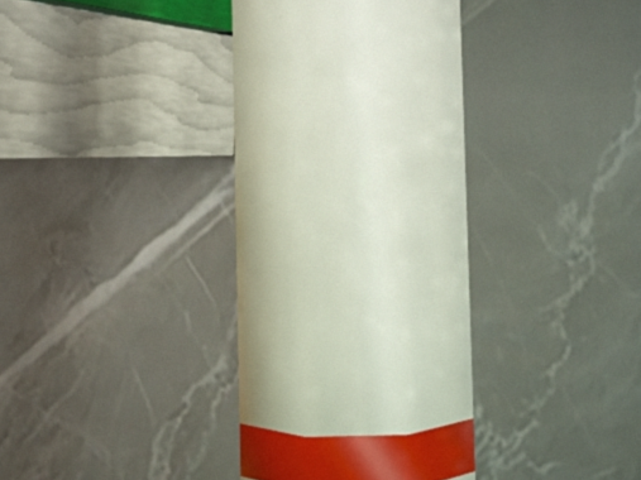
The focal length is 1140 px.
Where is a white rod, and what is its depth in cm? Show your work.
Pixel: (323, 133)
Edges: (234, 106), (462, 102)
Size in the image = √((462 − 234)² + (106 − 102)²) = 228 px
True size ≈ 1.8 cm
Depth = focal length × true size ÷ size in the image = 1140 × 1.8 ÷ 228 = 9.0 cm
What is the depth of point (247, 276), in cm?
8.8
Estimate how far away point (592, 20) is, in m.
0.26
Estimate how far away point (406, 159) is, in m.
0.08
